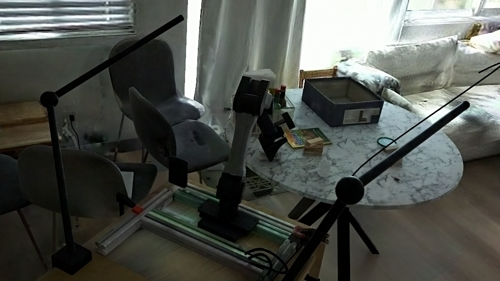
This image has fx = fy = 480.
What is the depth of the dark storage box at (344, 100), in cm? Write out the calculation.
True size ≈ 37.6 cm
Edges: (305, 103), (382, 99)
Size in pixels = sqrt((382 - 305)^2 + (103 - 99)^2) = 77 px
Distance from the camera = focal length * true size / size in pixels = 480 * 37.6 / 77 = 234.4 cm
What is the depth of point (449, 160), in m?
2.059
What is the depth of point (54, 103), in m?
1.534
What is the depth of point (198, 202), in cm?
163.4
